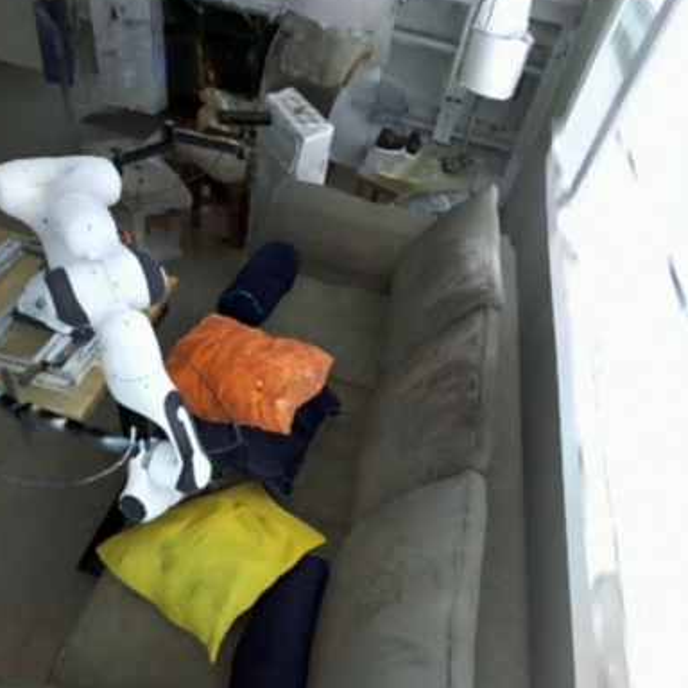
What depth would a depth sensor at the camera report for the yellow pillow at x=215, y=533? 4.1 feet
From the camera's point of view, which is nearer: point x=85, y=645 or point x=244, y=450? Point x=85, y=645
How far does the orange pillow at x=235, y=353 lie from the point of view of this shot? 4.7 feet
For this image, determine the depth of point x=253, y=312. 6.4 feet
